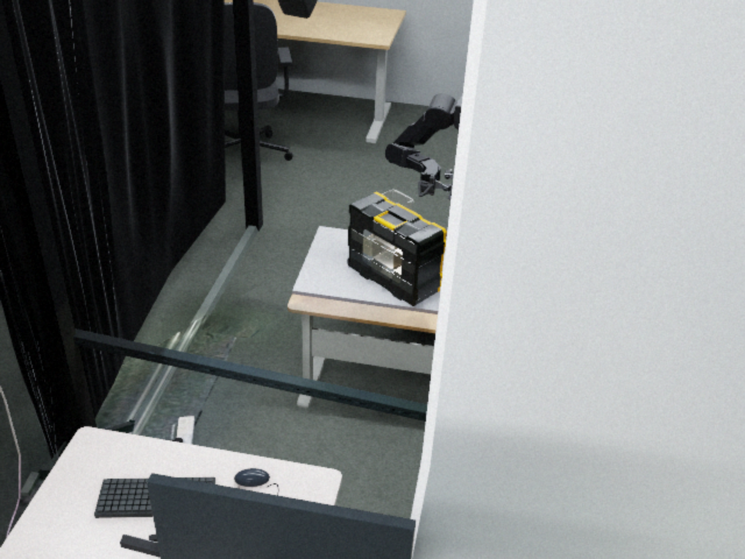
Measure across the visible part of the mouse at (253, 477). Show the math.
True span ≈ 10.1 cm
Endpoints: (234, 477), (269, 477)
Span in pixels = 269 - 234 = 35 px
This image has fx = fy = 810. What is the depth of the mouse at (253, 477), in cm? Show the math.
Depth = focal length × true span / span in pixels = 810 × 10.1 / 35 = 233.7 cm
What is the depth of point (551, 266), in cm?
146.4
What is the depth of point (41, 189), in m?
2.39
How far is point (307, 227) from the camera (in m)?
4.82
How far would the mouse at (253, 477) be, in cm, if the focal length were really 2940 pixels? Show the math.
Depth = focal length × true span / span in pixels = 2940 × 10.1 / 35 = 848.4 cm
